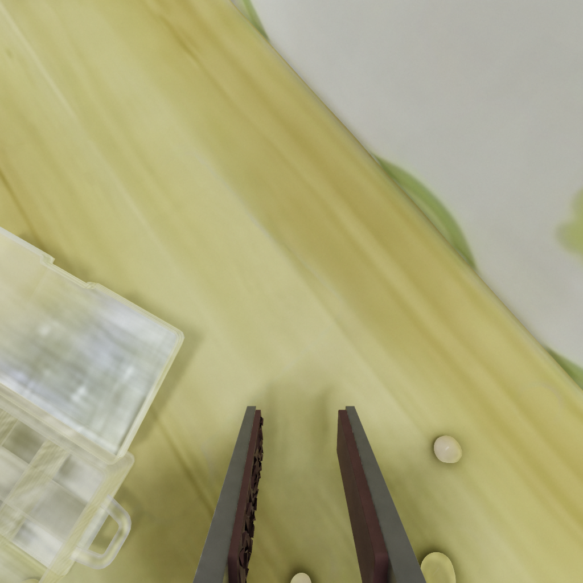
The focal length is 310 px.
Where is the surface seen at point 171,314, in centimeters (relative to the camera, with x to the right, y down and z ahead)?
(-7.3, 1.4, 18.5)

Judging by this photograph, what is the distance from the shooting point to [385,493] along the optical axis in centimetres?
8.1

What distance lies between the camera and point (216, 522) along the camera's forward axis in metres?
0.073

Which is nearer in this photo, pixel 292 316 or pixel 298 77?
pixel 292 316

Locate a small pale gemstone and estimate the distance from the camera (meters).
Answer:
(450,447), 0.162 meters

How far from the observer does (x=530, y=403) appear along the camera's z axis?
0.173 m

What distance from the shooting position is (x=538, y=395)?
0.174m

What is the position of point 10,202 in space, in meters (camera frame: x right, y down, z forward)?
(-0.186, -0.059, 0.203)

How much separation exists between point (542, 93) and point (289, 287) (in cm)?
13.9

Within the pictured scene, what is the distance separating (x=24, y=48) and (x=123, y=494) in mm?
323

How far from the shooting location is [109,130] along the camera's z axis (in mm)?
217

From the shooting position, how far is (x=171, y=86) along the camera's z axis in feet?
0.742

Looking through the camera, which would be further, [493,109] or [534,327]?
[534,327]

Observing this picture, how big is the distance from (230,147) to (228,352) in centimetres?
14.0

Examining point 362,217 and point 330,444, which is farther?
point 362,217

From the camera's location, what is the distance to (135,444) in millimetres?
168

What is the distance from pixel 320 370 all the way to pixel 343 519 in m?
0.075

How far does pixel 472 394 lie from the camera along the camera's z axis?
0.175 meters
